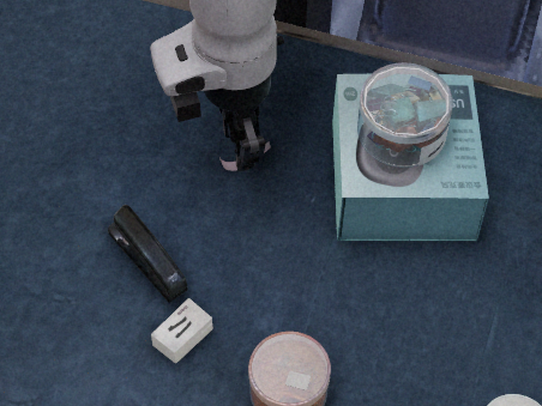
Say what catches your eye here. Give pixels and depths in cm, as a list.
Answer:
- teal box (451, 189): 143.9 cm
- black stapler (126, 237): 145.5 cm
- small white box (176, 334): 141.1 cm
- clear round jar (390, 151): 142.6 cm

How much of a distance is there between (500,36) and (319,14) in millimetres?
282

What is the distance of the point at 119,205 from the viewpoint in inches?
60.39

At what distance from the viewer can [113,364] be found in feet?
4.67

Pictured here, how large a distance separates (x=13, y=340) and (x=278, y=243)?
0.32 meters

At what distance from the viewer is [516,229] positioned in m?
1.52

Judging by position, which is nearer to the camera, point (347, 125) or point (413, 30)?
point (347, 125)

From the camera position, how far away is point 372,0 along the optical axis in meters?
1.86

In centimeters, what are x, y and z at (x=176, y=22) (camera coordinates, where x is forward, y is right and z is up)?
(168.7, -12.3, 23.7)

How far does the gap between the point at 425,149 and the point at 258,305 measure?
260 millimetres

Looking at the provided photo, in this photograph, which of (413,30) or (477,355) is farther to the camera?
(413,30)

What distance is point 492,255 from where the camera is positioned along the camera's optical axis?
1.50 metres

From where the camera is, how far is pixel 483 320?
1455mm

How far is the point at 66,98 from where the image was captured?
1.62 metres

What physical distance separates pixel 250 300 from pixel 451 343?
234mm

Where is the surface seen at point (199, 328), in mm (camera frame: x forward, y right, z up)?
(1415, -79, -139)

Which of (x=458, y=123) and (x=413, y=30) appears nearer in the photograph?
(x=458, y=123)

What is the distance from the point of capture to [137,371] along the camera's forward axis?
141.8 cm
